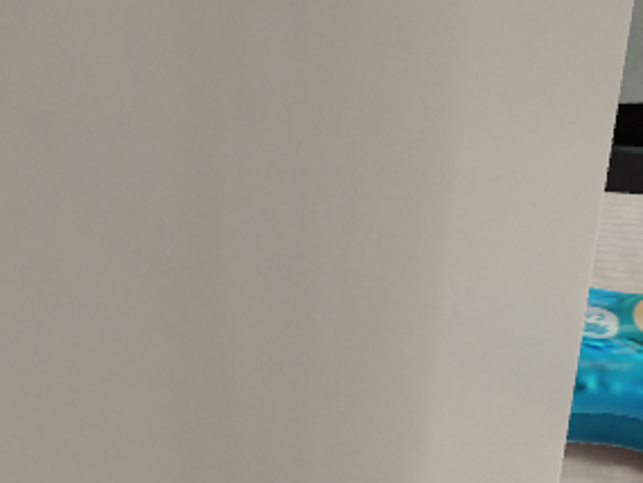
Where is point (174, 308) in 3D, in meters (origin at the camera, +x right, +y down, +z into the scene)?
(-0.019, 0.009, 0.174)

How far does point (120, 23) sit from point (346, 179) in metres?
0.034

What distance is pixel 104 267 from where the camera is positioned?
17.7 cm

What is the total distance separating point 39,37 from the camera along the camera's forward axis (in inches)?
6.68

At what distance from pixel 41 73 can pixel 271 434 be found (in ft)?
0.185

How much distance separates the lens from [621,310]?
14.68 inches

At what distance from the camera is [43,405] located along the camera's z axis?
190 mm

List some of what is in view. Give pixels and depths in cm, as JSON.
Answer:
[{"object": "white trash bin", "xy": [129, 373], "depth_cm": 18.0}]

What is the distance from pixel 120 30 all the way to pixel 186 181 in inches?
0.82

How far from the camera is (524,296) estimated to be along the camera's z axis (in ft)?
0.738

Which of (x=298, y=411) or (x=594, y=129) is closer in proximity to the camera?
(x=298, y=411)

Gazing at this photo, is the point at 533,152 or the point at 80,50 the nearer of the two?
the point at 80,50

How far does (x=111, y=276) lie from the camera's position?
0.177m

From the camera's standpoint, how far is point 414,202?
17.3 cm

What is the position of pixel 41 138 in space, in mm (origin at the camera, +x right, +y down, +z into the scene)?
(-37, -14, 175)

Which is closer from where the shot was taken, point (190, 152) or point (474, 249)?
point (190, 152)

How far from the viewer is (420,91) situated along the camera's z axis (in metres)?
0.167

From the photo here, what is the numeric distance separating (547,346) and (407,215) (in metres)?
0.082
